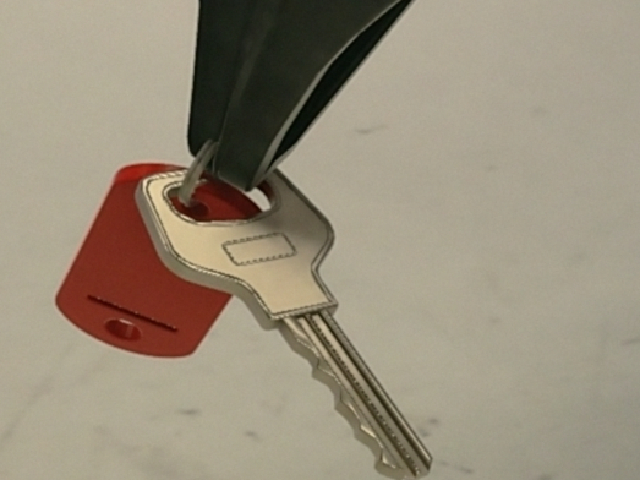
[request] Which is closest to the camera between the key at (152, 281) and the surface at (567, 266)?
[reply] the key at (152, 281)
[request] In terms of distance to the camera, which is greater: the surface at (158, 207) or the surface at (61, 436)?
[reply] the surface at (61, 436)
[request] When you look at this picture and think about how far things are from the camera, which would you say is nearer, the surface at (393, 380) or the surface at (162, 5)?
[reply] the surface at (393, 380)
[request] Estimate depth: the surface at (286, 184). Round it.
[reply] about 27 cm
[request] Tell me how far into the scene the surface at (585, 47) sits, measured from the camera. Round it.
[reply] about 63 cm
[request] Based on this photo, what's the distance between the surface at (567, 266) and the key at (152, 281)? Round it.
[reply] about 24 cm
